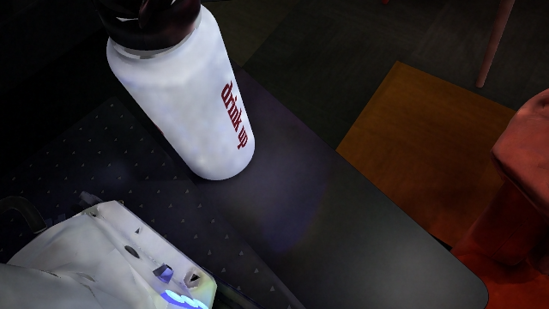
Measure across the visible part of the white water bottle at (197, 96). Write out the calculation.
True span ≈ 8.5 cm
Edges: (146, 115), (236, 83)
Span in pixels = √((236 - 146)² + (115 - 83)²) = 96 px
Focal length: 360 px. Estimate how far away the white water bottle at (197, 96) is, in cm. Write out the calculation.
Distance from the camera = focal length × true span / span in pixels = 360 × 8.5 / 96 = 31.9 cm
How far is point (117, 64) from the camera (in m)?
0.27
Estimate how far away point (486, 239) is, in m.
0.74
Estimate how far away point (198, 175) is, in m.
0.44
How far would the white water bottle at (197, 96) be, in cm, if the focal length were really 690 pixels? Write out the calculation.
Distance from the camera = focal length × true span / span in pixels = 690 × 8.5 / 96 = 61.1 cm
